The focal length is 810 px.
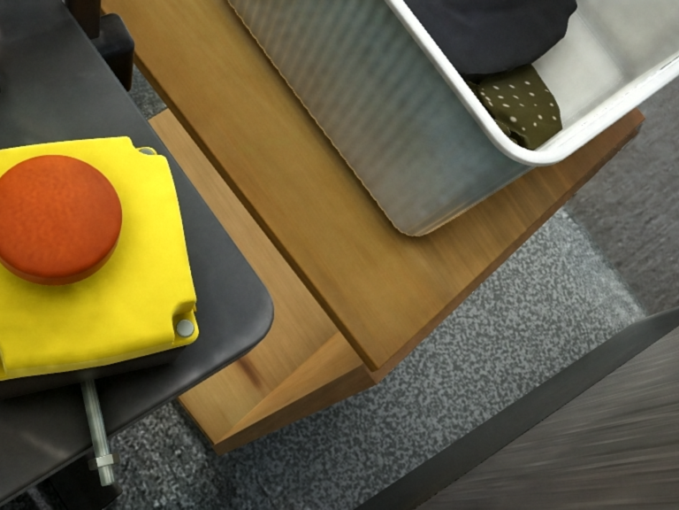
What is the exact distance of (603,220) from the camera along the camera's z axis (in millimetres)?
1456

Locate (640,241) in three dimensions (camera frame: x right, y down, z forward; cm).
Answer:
(53.6, -2.4, 146.5)

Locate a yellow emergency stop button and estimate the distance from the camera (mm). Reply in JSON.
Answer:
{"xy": [28, 299], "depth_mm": 259}

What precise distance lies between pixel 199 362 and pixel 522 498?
17.91 inches

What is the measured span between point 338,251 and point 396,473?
73.1 centimetres

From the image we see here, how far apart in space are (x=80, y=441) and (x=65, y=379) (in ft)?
0.092

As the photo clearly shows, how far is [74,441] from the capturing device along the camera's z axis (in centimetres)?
31.8

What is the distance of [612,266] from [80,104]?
4.019ft

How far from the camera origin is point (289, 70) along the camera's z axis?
1.818 feet

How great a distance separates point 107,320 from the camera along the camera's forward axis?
0.266 meters

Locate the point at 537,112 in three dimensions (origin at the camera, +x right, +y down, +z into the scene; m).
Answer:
(0.142, -0.102, 0.587)

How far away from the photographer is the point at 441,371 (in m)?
1.276

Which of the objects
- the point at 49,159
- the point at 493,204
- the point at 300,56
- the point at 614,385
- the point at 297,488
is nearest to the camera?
the point at 49,159

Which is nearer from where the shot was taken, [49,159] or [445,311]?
[49,159]

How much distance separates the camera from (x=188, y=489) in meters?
1.114

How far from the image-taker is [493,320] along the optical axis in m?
1.331

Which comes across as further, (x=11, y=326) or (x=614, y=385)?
(x=614, y=385)

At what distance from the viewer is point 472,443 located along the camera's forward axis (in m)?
1.126
